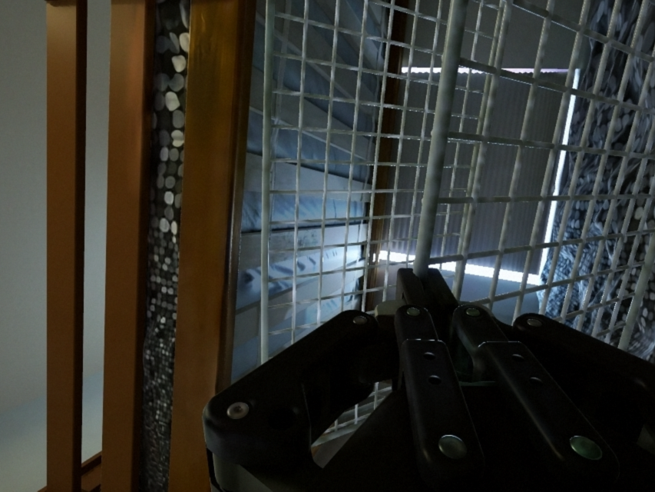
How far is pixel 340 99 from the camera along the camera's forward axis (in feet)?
1.085

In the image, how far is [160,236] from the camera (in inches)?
26.69

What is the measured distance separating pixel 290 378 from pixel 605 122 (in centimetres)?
104.9

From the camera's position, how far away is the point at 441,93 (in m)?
0.138

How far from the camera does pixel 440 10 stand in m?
0.348

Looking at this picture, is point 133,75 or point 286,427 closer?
point 286,427

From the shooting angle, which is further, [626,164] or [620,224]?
[620,224]

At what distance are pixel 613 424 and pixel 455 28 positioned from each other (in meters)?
0.136

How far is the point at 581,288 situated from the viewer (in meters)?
0.882

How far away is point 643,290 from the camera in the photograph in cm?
28.6

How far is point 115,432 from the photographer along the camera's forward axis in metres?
0.747

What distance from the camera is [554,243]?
0.688 feet

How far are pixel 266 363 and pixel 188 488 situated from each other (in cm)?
75.0

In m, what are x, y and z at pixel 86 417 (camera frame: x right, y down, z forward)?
(-0.835, 0.596, 1.379)

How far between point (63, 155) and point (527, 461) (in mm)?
865

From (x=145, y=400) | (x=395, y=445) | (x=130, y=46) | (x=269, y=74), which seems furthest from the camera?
(x=145, y=400)

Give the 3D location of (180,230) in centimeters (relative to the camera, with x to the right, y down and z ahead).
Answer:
(-24.0, -2.6, 64.4)
